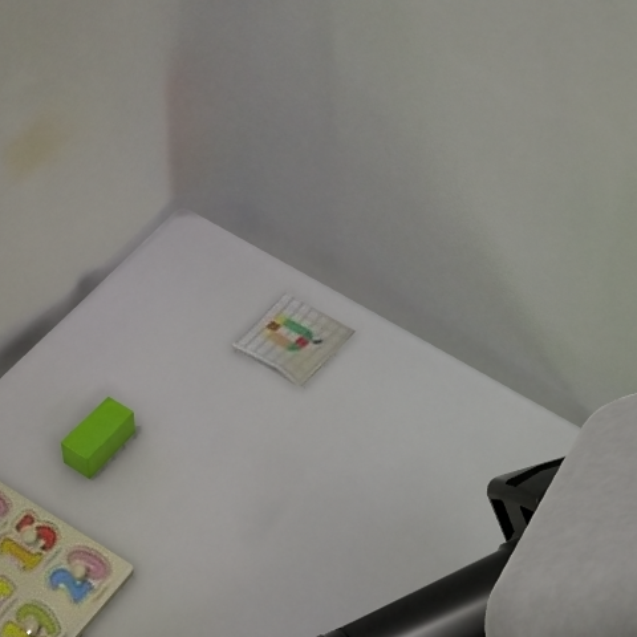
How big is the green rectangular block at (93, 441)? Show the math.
True size ≈ 7.0 cm
Edge pixels: (69, 466), (128, 407)
Size in the image = sqrt((128 - 69)^2 + (466 - 407)^2) = 83 px
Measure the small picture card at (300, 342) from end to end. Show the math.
True size ≈ 7.5 cm
Edge pixels: (260, 318), (327, 359)
Size in the image = sqrt((327 - 260)^2 + (359 - 318)^2) = 79 px
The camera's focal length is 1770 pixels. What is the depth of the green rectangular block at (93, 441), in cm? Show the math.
Depth = focal length * true size / size in the image = 1770 * 7.0 / 83 = 149.3 cm
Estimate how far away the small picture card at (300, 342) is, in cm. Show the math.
Depth = focal length * true size / size in the image = 1770 * 7.5 / 79 = 168.0 cm
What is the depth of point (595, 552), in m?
0.605
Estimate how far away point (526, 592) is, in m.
0.613
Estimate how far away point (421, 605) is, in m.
1.068
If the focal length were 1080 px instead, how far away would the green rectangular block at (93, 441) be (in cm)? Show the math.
Depth = focal length * true size / size in the image = 1080 * 7.0 / 83 = 91.1 cm
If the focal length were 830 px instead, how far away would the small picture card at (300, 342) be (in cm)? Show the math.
Depth = focal length * true size / size in the image = 830 * 7.5 / 79 = 78.8 cm
